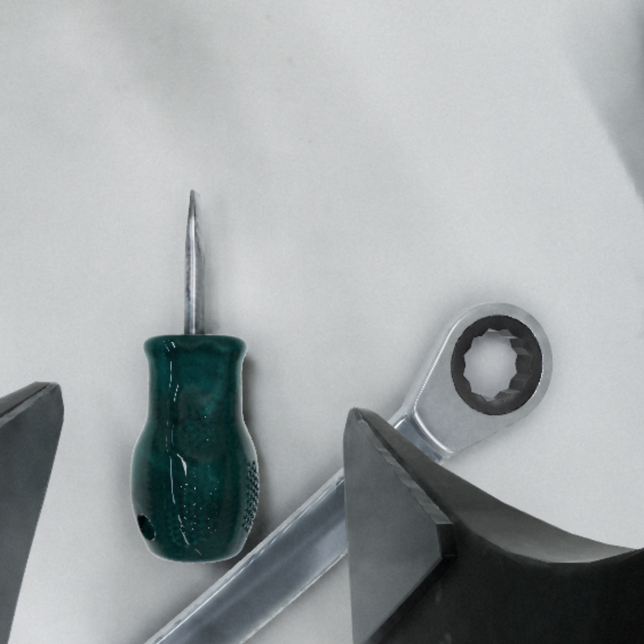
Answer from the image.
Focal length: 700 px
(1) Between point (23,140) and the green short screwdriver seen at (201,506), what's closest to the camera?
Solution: The green short screwdriver seen at (201,506)
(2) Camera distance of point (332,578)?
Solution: 20.4 cm
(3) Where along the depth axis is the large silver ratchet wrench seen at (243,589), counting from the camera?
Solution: 19.1 cm
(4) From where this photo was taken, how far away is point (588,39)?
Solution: 21.7 cm
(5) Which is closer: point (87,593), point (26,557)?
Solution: Point (26,557)
